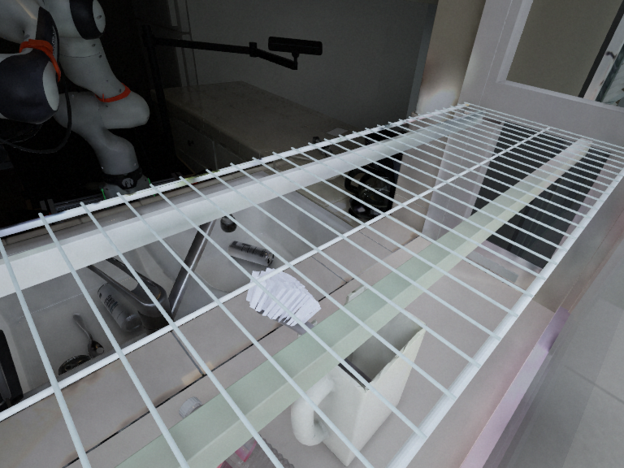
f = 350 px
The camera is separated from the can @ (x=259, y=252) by 4 ft.
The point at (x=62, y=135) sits 6 ft from the camera.
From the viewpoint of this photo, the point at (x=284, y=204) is 4 ft away.
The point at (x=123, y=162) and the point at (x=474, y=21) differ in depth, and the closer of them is the point at (x=474, y=21).
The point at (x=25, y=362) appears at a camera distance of 3 ft.
